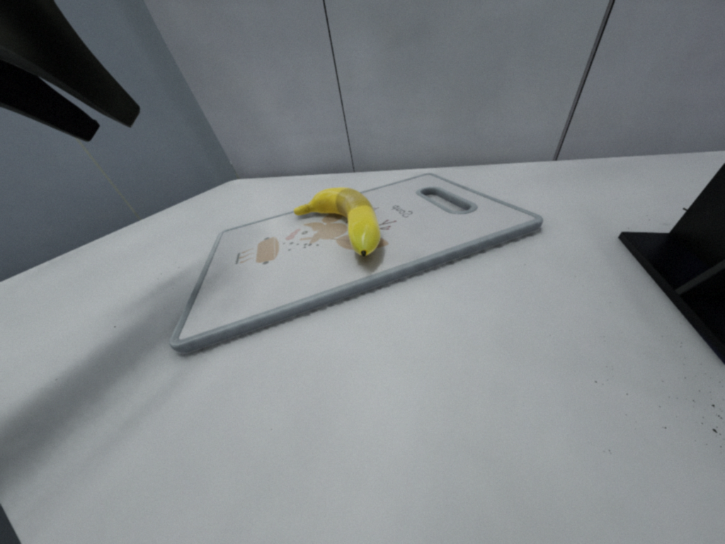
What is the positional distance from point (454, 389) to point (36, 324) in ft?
1.43

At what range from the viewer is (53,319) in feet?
0.82

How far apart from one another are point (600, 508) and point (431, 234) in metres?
0.20

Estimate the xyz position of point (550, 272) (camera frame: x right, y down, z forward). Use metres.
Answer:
(0.156, 0.000, 0.184)

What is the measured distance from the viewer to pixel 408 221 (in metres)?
0.27

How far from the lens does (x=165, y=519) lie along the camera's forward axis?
105 mm

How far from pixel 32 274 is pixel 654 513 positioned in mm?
709

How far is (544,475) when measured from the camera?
0.314ft

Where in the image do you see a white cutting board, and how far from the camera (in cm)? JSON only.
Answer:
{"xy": [239, 262], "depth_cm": 25.9}

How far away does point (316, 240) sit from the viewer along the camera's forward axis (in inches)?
10.61

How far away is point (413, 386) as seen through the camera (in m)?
0.13

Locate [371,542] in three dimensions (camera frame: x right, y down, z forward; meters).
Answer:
(0.004, 0.109, 0.089)

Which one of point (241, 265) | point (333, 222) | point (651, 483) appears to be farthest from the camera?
point (333, 222)

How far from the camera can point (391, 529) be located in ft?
0.30

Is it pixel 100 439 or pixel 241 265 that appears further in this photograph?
pixel 241 265

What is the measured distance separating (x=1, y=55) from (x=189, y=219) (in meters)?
0.35

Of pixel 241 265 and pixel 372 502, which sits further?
pixel 241 265

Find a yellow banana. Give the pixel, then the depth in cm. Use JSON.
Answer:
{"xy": [355, 205], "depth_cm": 24.4}

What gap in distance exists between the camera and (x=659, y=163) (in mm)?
303
